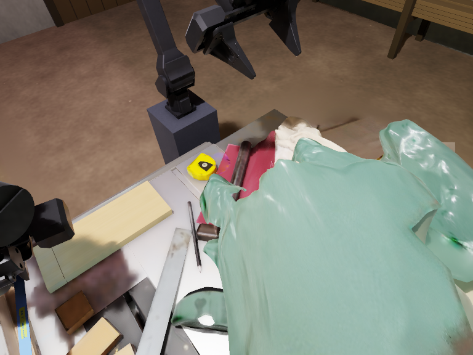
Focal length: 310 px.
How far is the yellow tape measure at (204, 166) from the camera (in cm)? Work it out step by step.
Real size: about 6.0 cm
Endpoints: (193, 178), (212, 159)
Size in pixels = sqrt((212 - 193)^2 + (178 - 159)^2) = 27 px
Distance = focal length * real size / size in pixels = 310 * 6.0 / 27 = 68.9 cm
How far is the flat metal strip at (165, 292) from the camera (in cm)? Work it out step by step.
Real size: about 3.4 cm
Endpoints: (155, 290), (174, 295)
Size in pixels = sqrt((174 - 155)^2 + (295 - 290)^2) = 20 px
Distance = focal length * real size / size in pixels = 310 * 3.4 / 20 = 52.7 cm
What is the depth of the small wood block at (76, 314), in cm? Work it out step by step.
Real size: about 4.7 cm
Endpoints: (66, 300), (83, 323)
Size in pixels = sqrt((83 - 66)^2 + (323 - 300)^2) = 29 px
Distance = focal length * real size / size in pixels = 310 * 4.7 / 29 = 50.2 cm
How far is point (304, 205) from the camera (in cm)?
31.0
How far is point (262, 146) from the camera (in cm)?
68.0
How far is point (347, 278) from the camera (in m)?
0.305
